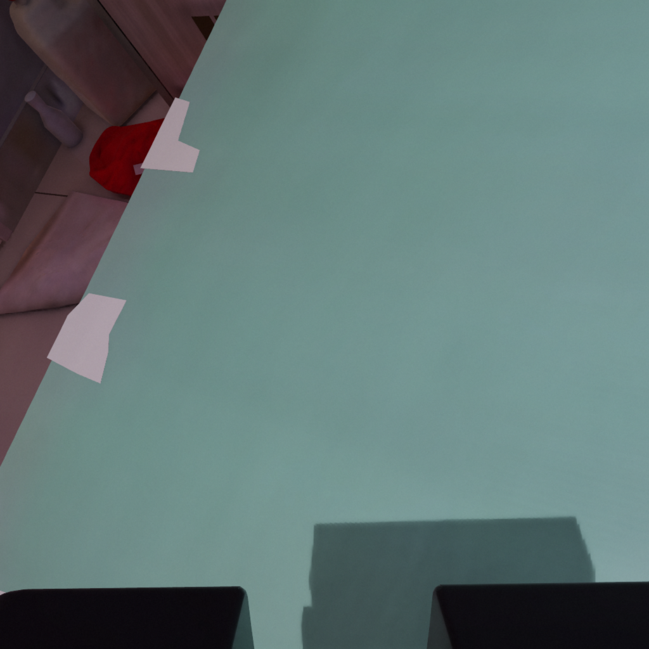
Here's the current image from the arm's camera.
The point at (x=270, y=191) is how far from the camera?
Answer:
About 38.4 centimeters
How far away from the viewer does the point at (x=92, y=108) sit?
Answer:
About 134.9 centimeters
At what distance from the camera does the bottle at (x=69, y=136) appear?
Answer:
About 134.6 centimeters
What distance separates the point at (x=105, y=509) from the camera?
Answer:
About 33.4 centimeters
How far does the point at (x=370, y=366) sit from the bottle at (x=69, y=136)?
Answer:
About 122.1 centimeters
